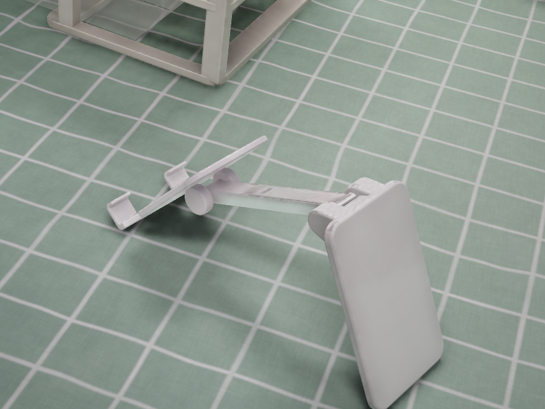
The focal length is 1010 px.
the white drawer organizer at 278,16 distance from lens = 851 millimeters
depth to the spot at pixel 209,20 = 735 millimeters
the spot at pixel 317,230 to the spot at pixel 424,324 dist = 89 millimeters
depth to the spot at pixel 157,204 = 588 millimeters
distance camera to the spot at pixel 335,232 = 502 millimeters
